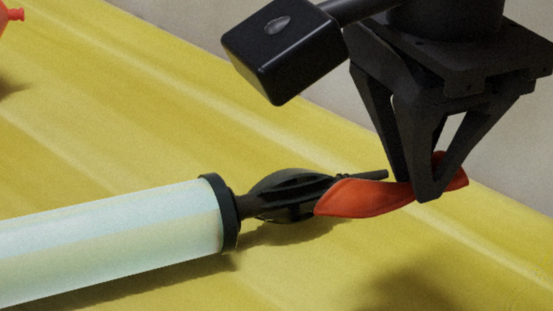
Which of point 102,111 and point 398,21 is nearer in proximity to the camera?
point 398,21

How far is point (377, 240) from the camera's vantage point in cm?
55.9

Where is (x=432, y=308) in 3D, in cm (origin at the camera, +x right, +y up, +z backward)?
(9.5, -9.3, -50.3)

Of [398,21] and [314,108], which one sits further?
[314,108]

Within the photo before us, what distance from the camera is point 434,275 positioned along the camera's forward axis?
0.530 meters

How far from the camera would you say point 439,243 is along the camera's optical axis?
1.835 feet

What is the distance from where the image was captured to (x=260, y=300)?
504 millimetres

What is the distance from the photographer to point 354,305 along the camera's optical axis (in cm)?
50.2

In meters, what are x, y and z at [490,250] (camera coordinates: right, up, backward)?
(0.145, -0.064, -0.554)

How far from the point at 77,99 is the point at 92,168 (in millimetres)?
109

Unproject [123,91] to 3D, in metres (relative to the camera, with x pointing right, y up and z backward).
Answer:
(-0.129, 0.055, -0.725)

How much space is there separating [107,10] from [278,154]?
319 mm

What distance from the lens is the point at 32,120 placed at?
0.675 m

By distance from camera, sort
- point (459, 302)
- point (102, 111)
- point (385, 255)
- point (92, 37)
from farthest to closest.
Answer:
point (92, 37)
point (102, 111)
point (385, 255)
point (459, 302)

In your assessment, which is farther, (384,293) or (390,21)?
(384,293)

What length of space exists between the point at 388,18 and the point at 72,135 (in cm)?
33.7

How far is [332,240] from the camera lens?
0.557 meters

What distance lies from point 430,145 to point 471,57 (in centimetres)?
5.9

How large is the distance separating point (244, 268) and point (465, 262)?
145 millimetres

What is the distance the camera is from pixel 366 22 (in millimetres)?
406

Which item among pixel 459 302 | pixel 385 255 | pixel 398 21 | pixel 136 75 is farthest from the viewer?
pixel 136 75

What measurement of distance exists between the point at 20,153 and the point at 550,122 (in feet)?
1.255

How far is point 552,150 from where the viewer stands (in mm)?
571
